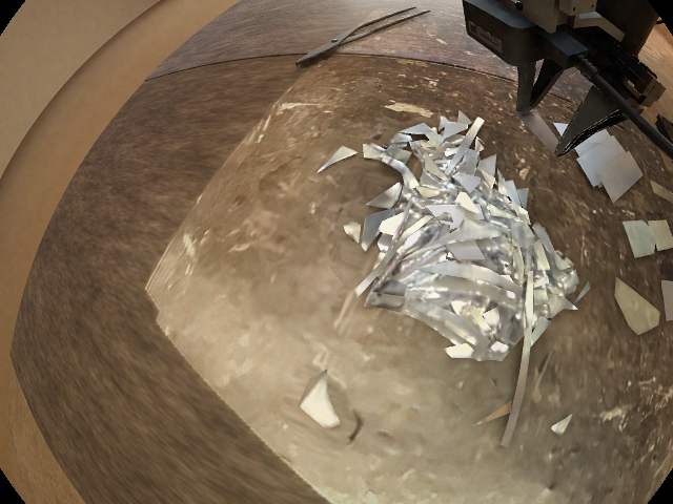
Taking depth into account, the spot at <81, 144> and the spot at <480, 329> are 1136 mm apart.
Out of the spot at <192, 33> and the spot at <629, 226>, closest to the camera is the spot at <629, 226>.
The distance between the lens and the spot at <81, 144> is 593 mm.
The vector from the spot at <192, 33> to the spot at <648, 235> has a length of 1392 mm.
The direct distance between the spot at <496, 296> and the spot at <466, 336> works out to 46 mm.
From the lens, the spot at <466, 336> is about 202 mm away.
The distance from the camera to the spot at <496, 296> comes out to 211 mm.
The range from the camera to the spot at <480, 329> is 206 mm.
